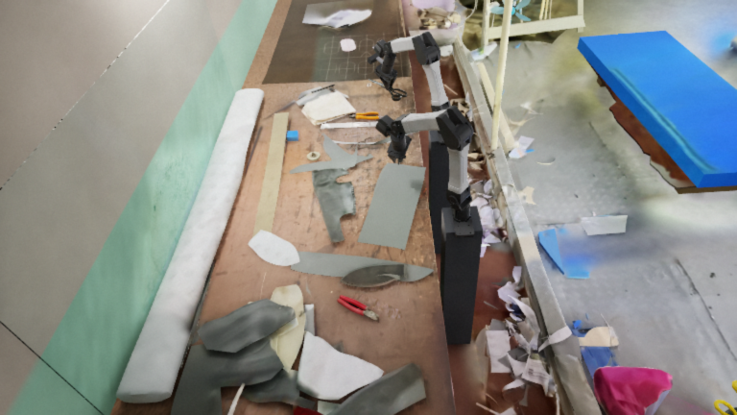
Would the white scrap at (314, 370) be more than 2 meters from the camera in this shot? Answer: no
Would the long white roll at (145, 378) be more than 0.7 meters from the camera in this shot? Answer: yes
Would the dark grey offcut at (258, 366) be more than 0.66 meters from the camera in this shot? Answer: yes
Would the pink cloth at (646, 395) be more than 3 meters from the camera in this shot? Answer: no
